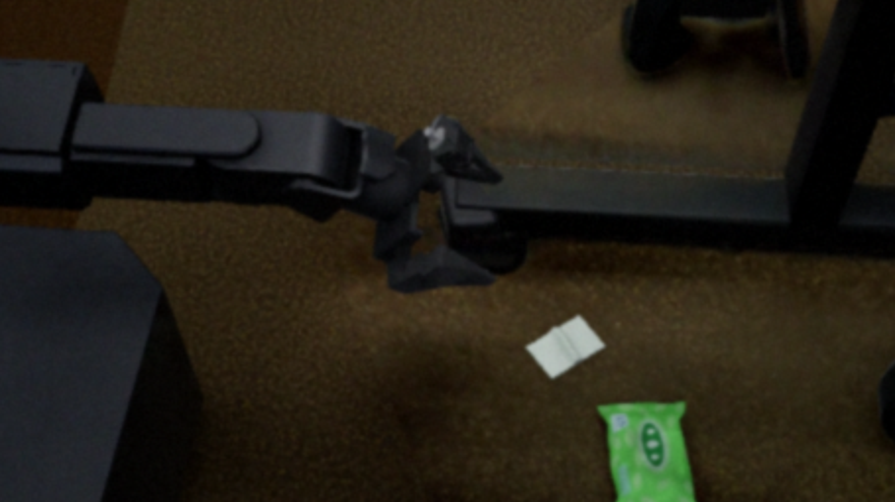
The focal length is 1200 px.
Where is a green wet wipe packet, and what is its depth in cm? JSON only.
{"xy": [642, 455], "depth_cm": 126.4}
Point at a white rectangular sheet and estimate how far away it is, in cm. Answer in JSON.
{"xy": [549, 349], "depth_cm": 137.8}
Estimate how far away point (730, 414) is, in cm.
133.0
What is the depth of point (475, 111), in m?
1.612
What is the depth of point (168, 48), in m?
1.690
